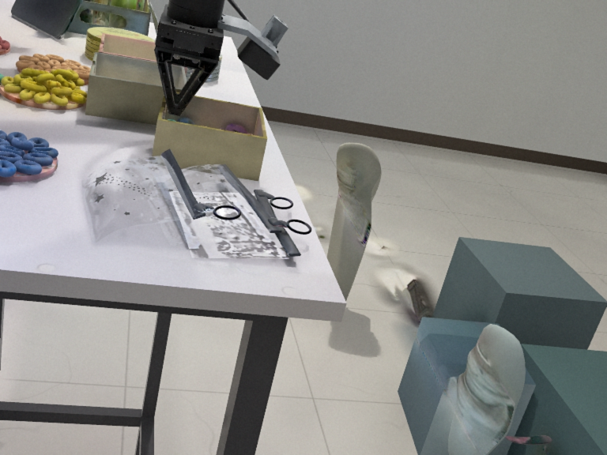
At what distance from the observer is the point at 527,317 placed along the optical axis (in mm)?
2510

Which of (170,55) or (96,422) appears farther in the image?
(96,422)

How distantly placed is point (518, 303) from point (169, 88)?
1.927m

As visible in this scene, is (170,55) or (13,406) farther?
(13,406)

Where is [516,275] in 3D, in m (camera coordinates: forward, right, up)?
(2.592, 0.747, -0.168)

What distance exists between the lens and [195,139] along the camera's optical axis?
0.771 m

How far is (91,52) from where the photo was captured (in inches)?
42.97

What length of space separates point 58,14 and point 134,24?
0.422 ft

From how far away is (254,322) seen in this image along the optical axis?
24.96 inches

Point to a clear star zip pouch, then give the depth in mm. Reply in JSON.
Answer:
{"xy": [137, 193], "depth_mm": 641}

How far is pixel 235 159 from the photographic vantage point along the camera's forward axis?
78.5 cm

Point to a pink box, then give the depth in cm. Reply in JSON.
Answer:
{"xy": [133, 47], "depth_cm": 107.2}

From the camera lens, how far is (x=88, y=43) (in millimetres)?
1095

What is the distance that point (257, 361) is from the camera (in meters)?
0.653

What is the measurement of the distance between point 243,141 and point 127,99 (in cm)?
18.4

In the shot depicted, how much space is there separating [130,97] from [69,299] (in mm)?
351

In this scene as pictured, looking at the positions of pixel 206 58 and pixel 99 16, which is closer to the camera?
pixel 206 58

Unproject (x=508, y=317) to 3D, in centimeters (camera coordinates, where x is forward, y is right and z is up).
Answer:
(249.3, 69.2, -30.6)

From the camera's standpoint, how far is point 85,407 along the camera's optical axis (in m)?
1.773
